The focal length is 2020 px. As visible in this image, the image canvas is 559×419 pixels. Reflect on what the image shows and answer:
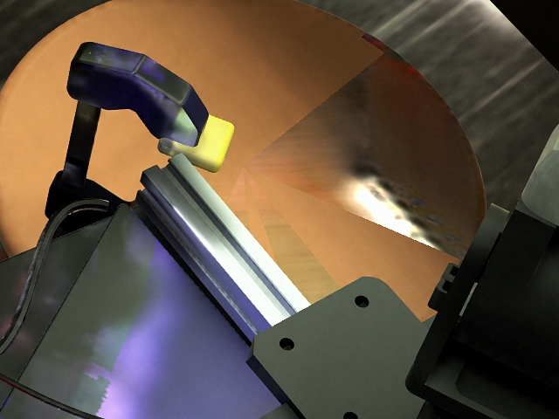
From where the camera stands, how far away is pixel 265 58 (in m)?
1.314

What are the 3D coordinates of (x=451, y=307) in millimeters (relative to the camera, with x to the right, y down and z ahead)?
(59, 34, 696)

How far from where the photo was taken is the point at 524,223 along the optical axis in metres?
0.664

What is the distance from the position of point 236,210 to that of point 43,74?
0.503ft

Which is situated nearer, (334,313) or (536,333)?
(536,333)

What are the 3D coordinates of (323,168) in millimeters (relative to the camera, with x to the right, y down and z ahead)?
(28, -26, 1267)

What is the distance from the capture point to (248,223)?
4.027ft

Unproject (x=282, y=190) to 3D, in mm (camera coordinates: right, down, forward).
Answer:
(2, -12, 1249)

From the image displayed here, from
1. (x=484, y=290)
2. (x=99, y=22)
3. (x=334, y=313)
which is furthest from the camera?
(x=99, y=22)

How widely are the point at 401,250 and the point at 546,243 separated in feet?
1.886

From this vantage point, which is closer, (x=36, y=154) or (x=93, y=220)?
(x=93, y=220)

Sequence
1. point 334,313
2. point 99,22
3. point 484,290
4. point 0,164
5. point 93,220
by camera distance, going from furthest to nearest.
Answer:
point 99,22, point 0,164, point 93,220, point 334,313, point 484,290

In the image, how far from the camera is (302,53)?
1.323 metres

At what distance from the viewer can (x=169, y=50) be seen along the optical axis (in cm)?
130.1

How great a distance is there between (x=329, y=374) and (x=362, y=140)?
511 mm

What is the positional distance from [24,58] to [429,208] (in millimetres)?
272

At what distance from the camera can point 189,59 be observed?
130.0cm

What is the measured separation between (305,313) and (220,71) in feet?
1.685

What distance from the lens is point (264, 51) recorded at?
131.8cm

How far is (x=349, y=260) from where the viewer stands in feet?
4.023

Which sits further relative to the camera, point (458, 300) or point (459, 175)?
point (459, 175)

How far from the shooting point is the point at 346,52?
52.43 inches

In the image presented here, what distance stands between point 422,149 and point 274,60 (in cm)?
11.4
